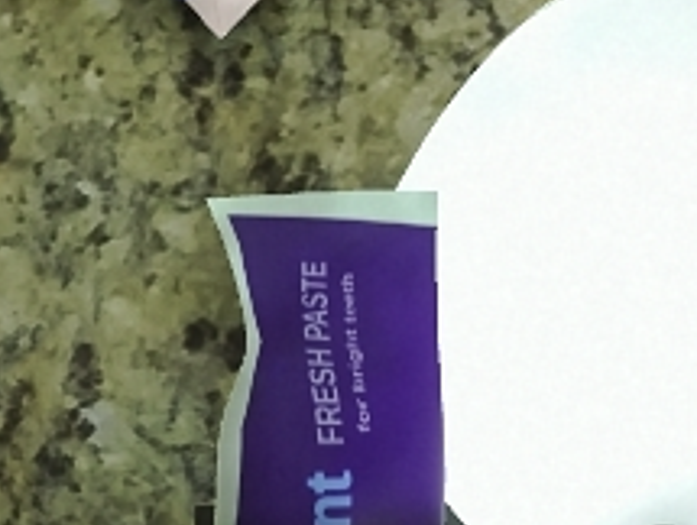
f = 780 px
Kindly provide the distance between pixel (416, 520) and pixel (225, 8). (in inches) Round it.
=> 5
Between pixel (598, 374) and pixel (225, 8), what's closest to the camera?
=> pixel (225, 8)
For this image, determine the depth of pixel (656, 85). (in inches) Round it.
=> 14
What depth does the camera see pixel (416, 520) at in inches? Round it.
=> 5
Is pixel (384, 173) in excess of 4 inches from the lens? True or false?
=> True
